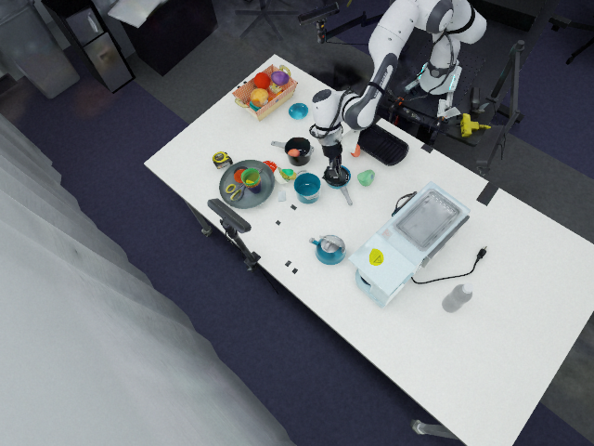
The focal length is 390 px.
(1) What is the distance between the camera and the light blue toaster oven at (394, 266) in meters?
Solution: 1.33m
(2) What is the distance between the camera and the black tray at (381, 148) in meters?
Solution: 1.80m
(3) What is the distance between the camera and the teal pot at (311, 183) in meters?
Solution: 1.74m
